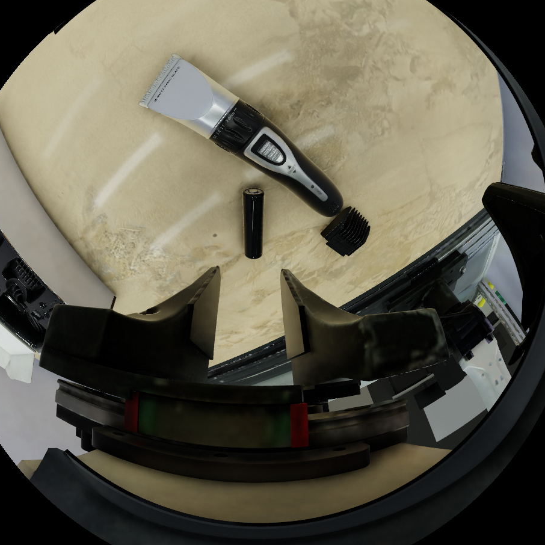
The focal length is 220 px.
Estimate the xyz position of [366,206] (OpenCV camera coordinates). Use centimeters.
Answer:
(10.2, -7.1, 21.3)

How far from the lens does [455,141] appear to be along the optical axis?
16.8cm

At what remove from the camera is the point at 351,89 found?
12.8cm

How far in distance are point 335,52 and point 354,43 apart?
0.022m

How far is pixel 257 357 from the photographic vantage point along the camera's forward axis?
1.321 feet

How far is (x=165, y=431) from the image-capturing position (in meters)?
0.026

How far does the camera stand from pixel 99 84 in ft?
0.263

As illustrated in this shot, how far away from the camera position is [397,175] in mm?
193

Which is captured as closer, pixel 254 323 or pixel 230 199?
pixel 230 199

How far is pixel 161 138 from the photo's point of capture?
0.129m

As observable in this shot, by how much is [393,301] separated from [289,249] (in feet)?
0.774

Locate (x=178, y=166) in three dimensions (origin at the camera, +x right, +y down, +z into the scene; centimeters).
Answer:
(-7.5, -8.5, 14.9)

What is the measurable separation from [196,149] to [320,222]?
13.8 cm

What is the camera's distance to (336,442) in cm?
3.0

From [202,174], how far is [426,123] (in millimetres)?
237

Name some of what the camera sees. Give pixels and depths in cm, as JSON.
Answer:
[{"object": "black comb attachment", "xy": [357, 237], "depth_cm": 22.1}, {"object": "white box", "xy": [53, 270], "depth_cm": 12.9}, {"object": "small black cylindrical battery", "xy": [254, 233], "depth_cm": 18.7}]

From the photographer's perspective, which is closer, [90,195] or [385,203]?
[90,195]

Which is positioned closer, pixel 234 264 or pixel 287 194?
pixel 287 194
